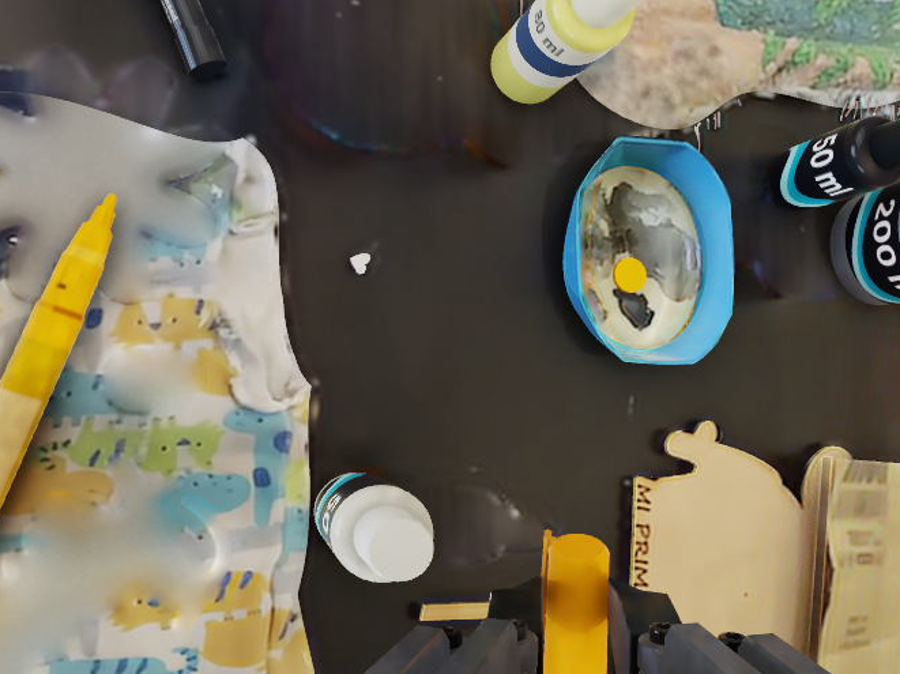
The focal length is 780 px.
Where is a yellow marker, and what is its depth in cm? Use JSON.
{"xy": [30, 395], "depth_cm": 27.6}
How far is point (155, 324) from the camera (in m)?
0.30
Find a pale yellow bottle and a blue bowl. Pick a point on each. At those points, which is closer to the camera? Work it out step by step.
Pale yellow bottle: at (556, 55), depth: about 31.0 cm
Blue bowl: at (689, 243), depth: about 38.5 cm
Comparison: 31.0 < 38.5
Answer: pale yellow bottle
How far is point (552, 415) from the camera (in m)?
0.36
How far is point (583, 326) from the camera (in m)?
0.37
